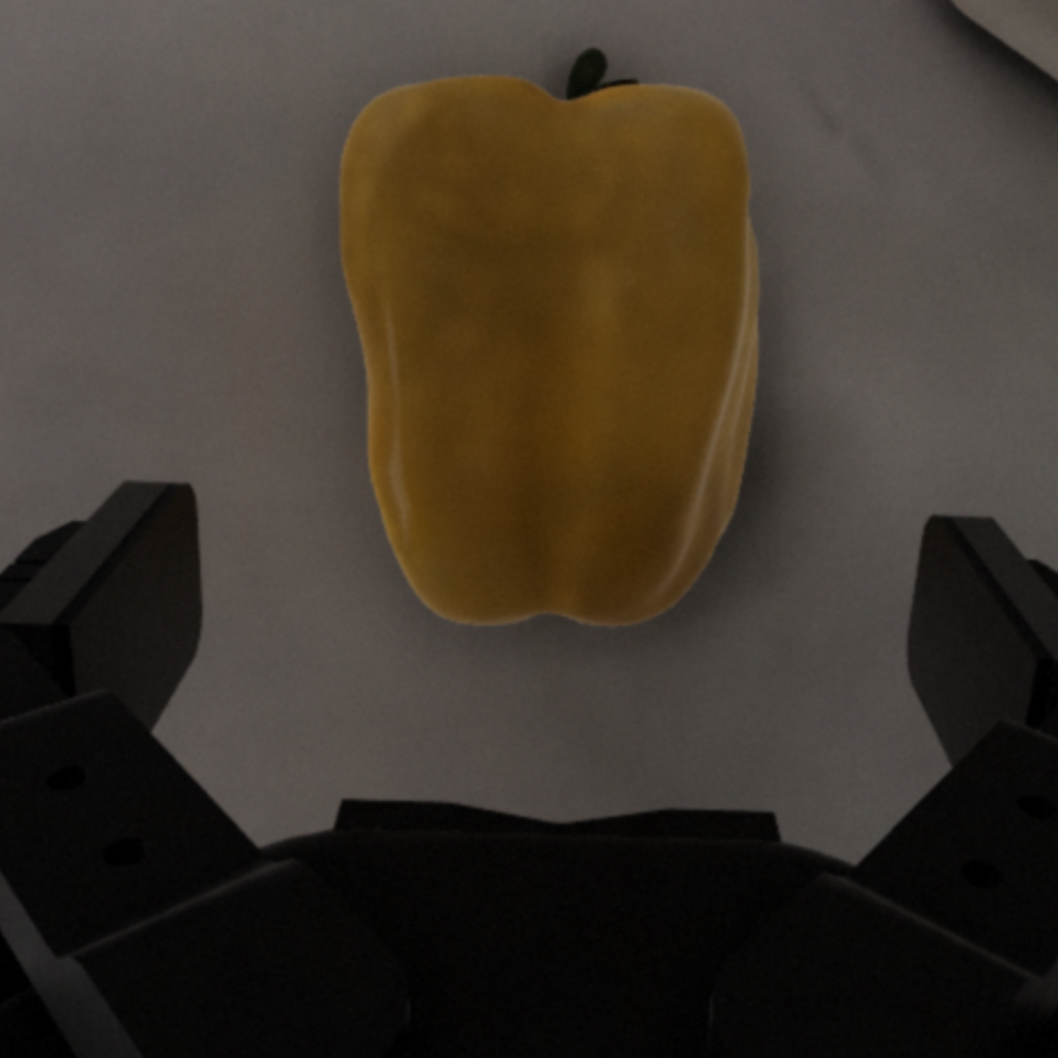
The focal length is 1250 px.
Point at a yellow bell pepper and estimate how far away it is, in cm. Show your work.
Position in the image: (522, 440)
Edge pixels: (533, 84), (583, 622)
Span in the image = √((583 - 533)² + (622 - 84)²) = 540 px
True span ≈ 8.2 cm
Distance from the camera = focal length × true span / span in the image = 1250 × 8.2 / 540 = 19.0 cm
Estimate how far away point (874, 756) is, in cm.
25.0
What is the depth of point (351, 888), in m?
0.079
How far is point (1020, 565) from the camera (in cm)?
13.2
